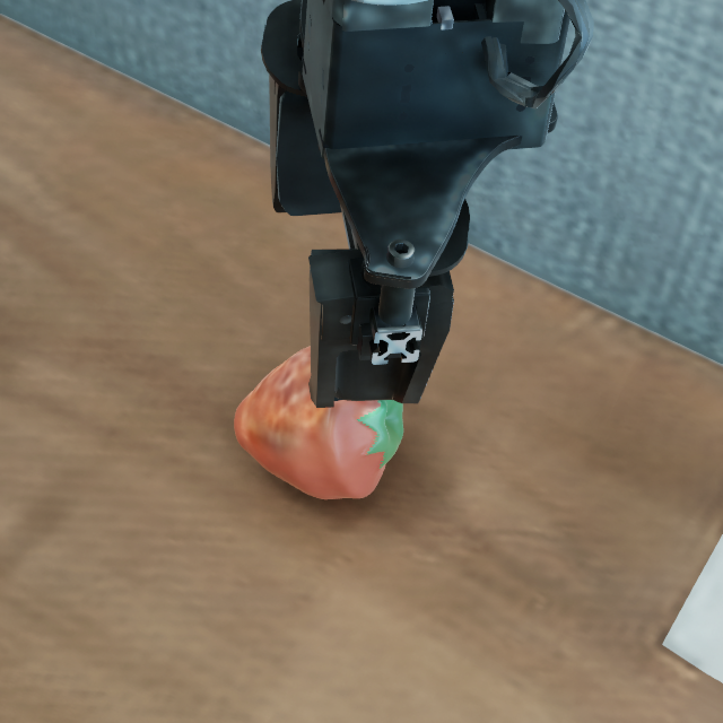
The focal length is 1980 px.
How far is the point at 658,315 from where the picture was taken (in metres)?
0.562

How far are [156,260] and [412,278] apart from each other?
0.626ft

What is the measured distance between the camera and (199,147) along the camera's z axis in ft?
1.953

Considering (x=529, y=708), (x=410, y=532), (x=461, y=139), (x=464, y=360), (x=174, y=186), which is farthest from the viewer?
(x=174, y=186)

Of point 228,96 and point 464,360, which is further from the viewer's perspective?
point 228,96

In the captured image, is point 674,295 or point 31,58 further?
point 31,58

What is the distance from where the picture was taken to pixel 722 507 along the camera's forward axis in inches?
20.01

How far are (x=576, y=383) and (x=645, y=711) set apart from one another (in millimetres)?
106

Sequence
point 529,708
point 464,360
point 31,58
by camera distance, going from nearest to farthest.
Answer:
point 529,708 → point 464,360 → point 31,58

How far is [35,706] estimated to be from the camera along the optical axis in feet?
1.484

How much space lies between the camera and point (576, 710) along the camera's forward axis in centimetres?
46.2

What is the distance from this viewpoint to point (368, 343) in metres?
0.402

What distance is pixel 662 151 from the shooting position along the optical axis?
1.727 ft

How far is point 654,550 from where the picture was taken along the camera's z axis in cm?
49.7

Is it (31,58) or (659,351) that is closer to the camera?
(659,351)

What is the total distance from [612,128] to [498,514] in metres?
0.111

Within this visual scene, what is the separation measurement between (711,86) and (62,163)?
7.70 inches

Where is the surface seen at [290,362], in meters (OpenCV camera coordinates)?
(-0.017, 0.000, 0.488)

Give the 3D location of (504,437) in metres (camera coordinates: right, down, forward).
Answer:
(0.038, 0.020, 0.520)

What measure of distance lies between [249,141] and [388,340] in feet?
0.703

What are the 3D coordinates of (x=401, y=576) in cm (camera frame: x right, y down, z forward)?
(1.0, 5.3, 48.6)

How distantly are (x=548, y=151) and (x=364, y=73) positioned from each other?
171mm

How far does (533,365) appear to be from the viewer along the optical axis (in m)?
0.540
